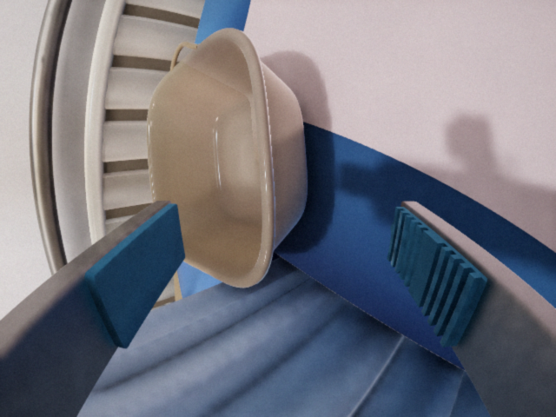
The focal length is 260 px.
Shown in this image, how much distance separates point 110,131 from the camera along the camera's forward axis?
319 mm

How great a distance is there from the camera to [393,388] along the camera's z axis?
0.540 ft

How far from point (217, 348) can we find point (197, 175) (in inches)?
8.32

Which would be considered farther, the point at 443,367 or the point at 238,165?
the point at 238,165

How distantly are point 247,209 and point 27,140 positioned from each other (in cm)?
37.8

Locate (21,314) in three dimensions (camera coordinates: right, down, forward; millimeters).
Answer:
(-43, 18, 24)

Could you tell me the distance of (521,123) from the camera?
0.10m

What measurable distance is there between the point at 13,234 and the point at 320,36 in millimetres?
549

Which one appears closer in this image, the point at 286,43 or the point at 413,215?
the point at 413,215

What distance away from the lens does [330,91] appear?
196mm

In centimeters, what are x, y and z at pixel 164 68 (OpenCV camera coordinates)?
(-18.1, -22.4, 33.9)

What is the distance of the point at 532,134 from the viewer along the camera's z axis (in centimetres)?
9.7

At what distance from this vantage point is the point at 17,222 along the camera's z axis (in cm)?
28.0

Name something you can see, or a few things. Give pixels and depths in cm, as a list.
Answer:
- metal pipe [44, 151]: 24.5 cm
- beige plastic basin [245, 151]: 27.8 cm

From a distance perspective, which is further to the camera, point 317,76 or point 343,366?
point 317,76

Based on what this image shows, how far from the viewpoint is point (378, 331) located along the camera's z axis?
0.20 metres

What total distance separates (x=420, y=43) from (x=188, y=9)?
1.187 feet

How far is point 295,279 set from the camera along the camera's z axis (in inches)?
10.55
